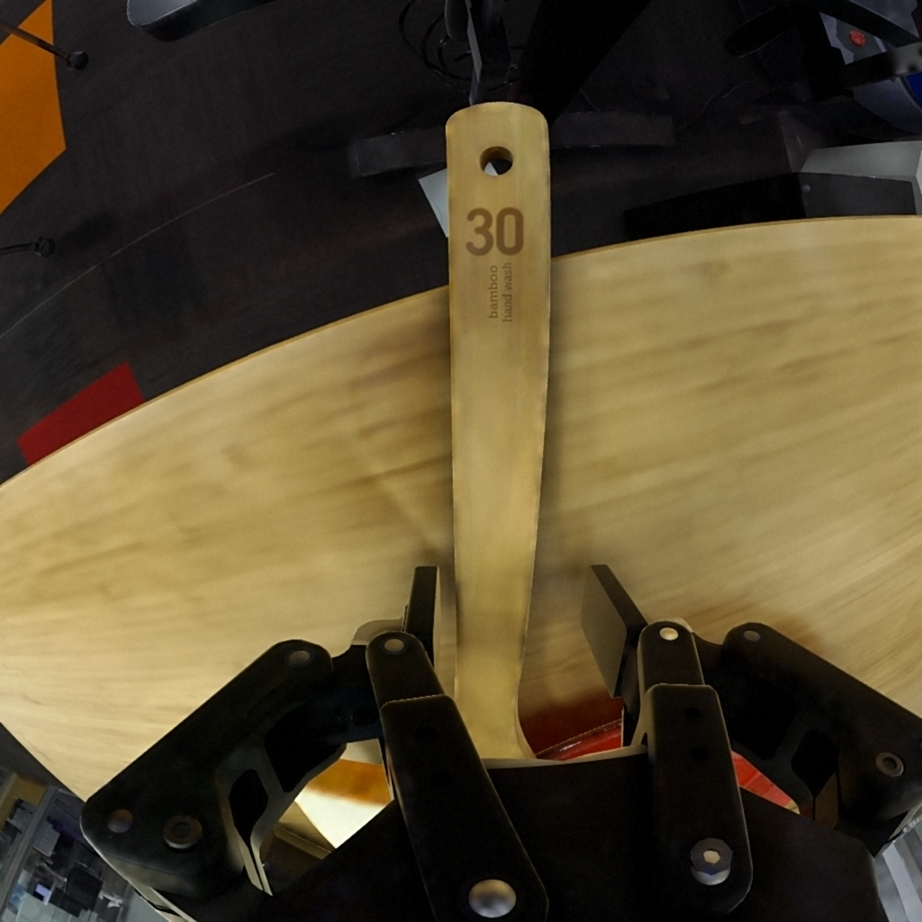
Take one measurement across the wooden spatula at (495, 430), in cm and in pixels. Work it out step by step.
Physical size: about 2.1 cm
Edges: (452, 431), (544, 430)
Apparent size = sqrt((544 - 452)^2 + (431 - 430)^2) = 92 px
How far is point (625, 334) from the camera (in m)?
0.112
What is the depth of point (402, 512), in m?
0.130
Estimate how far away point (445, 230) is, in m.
0.794
